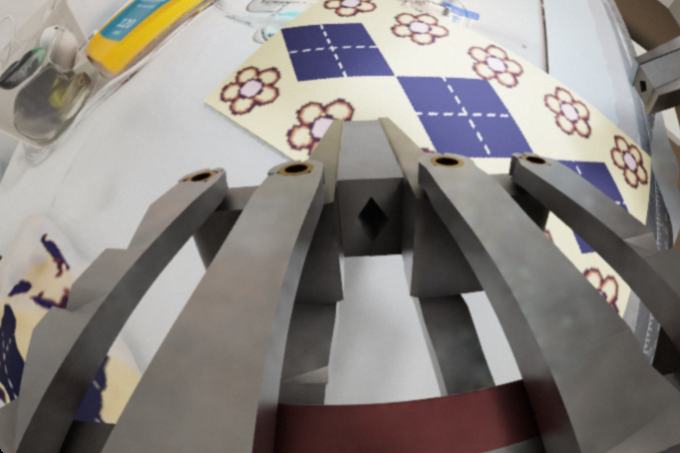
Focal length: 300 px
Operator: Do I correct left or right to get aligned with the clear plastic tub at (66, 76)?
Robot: left
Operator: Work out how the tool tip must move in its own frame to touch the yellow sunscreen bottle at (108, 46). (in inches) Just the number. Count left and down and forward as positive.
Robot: (+7.3, -2.8, +2.8)
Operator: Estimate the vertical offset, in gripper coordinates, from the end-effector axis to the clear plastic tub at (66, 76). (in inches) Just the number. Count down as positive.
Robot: -2.2
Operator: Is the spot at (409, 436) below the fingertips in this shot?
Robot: yes
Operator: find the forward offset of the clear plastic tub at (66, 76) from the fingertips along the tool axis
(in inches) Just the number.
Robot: 1.6
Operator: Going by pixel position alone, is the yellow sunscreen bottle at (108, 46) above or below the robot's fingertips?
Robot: above
